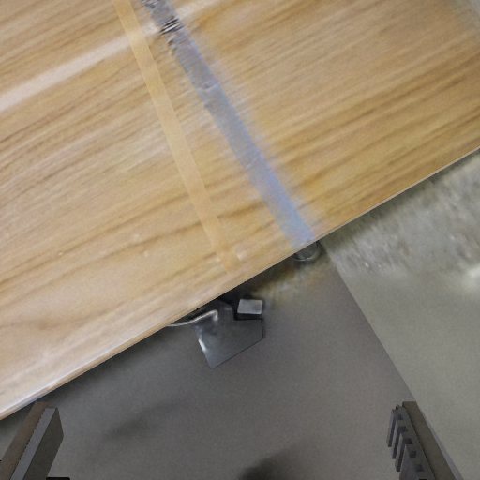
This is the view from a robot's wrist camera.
<question>What's the horizontal offset of point (253, 200) from the tool tip in this view (meters)? Number only. Positive means right.</question>
<answer>+0.015</answer>
<question>how much further forward from fingertips to point (81, 123)
Give it in meters. Number only.</question>
<answer>0.290</answer>
<question>left or right to line up w/ point (81, 123)?</question>
<answer>left</answer>
<question>Ignoring left-right and up-down, how far ahead of the fingers along the gripper's pointing direction is point (253, 200) (meters)? Number only.</question>
<answer>0.254</answer>
<question>Is the gripper to the left of point (423, 28) in the image?</question>
<answer>yes</answer>
<question>How far ahead of the fingertips is point (423, 28), measured along the gripper's pointing direction (meters)? Number only.</question>
<answer>0.338</answer>
